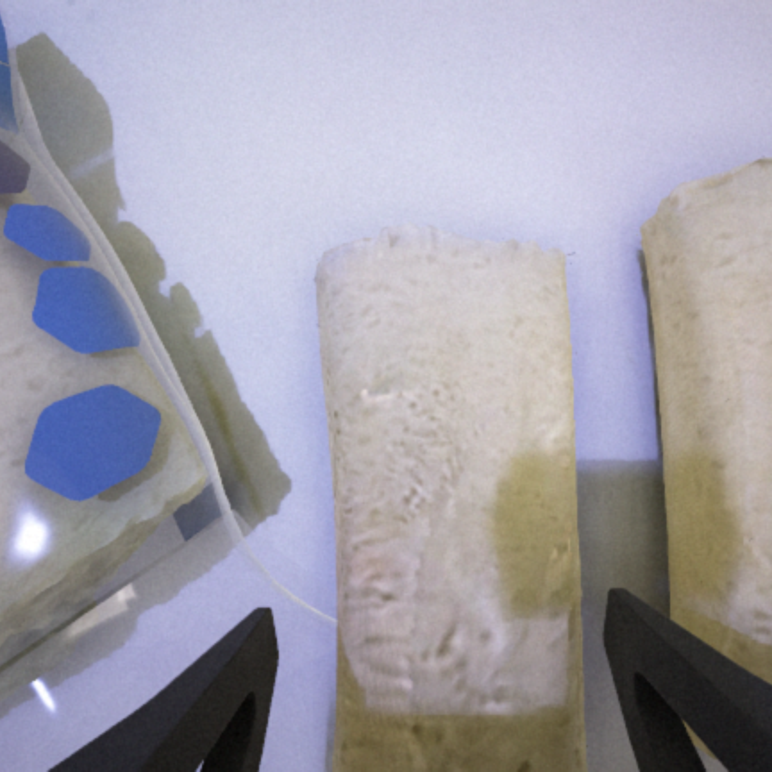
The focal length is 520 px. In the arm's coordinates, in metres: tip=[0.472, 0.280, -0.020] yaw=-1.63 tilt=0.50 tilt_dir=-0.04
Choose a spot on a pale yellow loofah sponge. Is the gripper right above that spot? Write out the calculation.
Pale yellow loofah sponge: pixel (494, 410)
Going straight down, the gripper lands at: (435, 577)
Offset right in the picture ≈ 0.013 m
Offset up in the picture ≈ 0.044 m
Picture right, in the arm's axes = (cos(yaw), sin(yaw)) = (cos(-1.63), sin(-1.63)) = (-0.059, -0.998)
Picture up, in the arm's axes = (-sin(yaw), cos(yaw)) = (0.998, -0.059)
Move = offset right × picture right + offset up × picture up = 0.013 × (-0.059, -0.998) + 0.044 × (0.998, -0.059) = (0.043, -0.016) m
Target = tip + move = (0.472, 0.280) + (0.043, -0.016) = (0.515, 0.264) m
Length of the move = √(0.043² + (-0.016)²) = 0.046 m
Lined up (within 0.02 m)? 0.046 ≥ 0.02, so no
